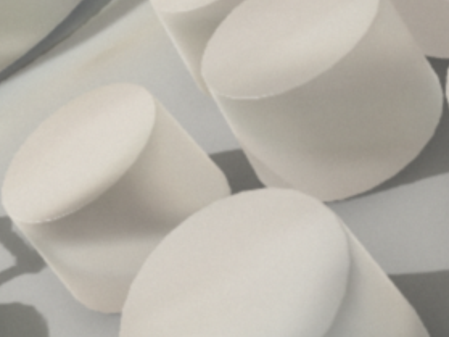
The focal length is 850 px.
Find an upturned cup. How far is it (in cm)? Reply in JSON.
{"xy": [356, 70], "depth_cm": 18.5}
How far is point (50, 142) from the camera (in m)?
0.222
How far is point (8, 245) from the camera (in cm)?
26.3
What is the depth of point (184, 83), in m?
0.276
